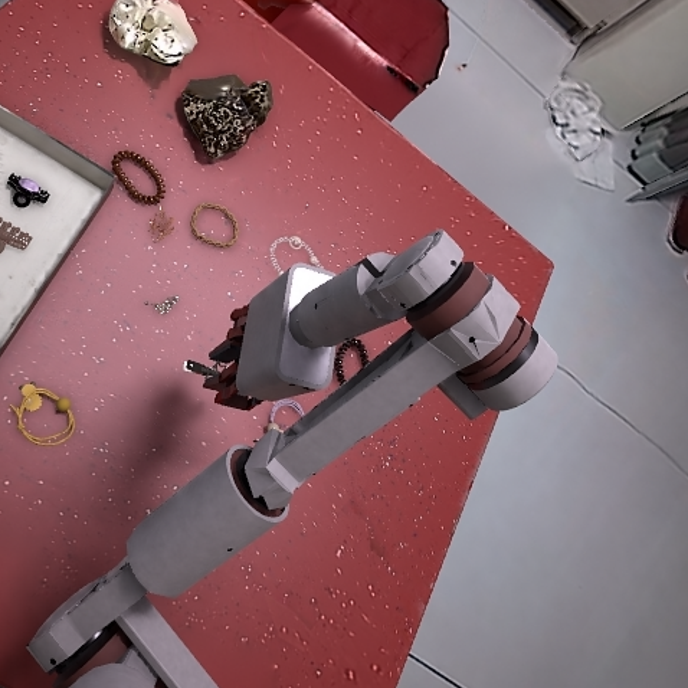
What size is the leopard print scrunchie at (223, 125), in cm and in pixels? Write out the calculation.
True span ~ 10.4 cm
Edges: (188, 121), (270, 110)
Span in pixels = sqrt((270 - 188)**2 + (121 - 110)**2) = 83 px
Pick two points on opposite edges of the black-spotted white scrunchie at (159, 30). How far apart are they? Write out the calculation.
True span ~ 11.2 cm
Edges: (112, 7), (196, 43)
Span in pixels = sqrt((196 - 112)**2 + (43 - 7)**2) = 91 px
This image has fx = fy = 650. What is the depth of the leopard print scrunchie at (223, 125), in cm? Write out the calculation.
Depth = focal length * true span / span in pixels = 650 * 10.4 / 83 = 81.4 cm
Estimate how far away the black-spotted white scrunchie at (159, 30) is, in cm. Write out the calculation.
Depth = focal length * true span / span in pixels = 650 * 11.2 / 91 = 80.0 cm
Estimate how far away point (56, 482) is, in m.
0.613
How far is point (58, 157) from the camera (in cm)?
69.2
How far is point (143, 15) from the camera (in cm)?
75.6
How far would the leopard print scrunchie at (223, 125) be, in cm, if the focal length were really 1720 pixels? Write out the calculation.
Depth = focal length * true span / span in pixels = 1720 * 10.4 / 83 = 215.5 cm
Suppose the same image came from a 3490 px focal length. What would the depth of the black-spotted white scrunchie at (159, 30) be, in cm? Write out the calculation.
Depth = focal length * true span / span in pixels = 3490 * 11.2 / 91 = 429.5 cm
